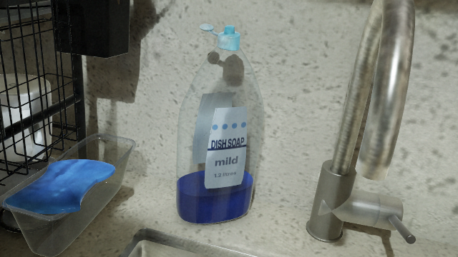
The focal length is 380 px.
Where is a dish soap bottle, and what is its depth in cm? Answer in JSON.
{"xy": [218, 192], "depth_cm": 54.0}
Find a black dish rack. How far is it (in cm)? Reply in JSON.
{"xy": [89, 21], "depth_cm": 47.4}
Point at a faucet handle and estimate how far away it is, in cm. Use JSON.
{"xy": [391, 215], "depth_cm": 51.5}
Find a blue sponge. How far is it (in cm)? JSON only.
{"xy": [74, 180], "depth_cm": 47.2}
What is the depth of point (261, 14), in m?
0.518
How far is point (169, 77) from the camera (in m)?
0.588
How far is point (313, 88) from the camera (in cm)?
53.9
